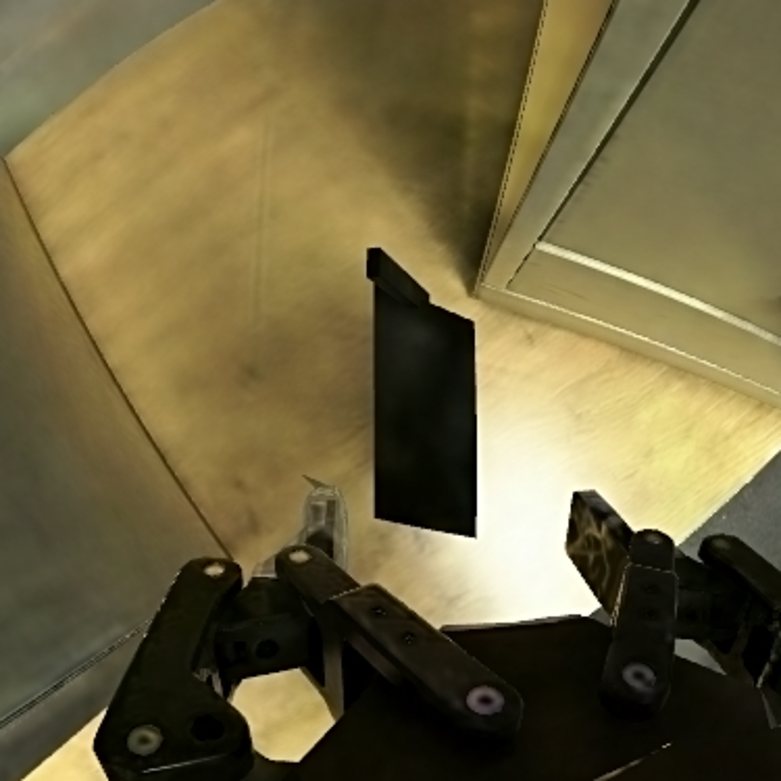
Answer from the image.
the surface at column 51, row 261 depth along approach from the gripper tips	0.263 m
the surface at column 555, row 573 depth along approach from the gripper tips	0.151 m
the black rectangular box located at column 430, row 388 depth along approach from the gripper tips	0.061 m
the surface at column 65, row 477 depth along approach from the gripper tips	0.075 m
gripper line-up move for the surface at column 555, row 573	0.114 m right and 0.136 m down
the surface at column 51, row 261 lateral side relative to the gripper	Left
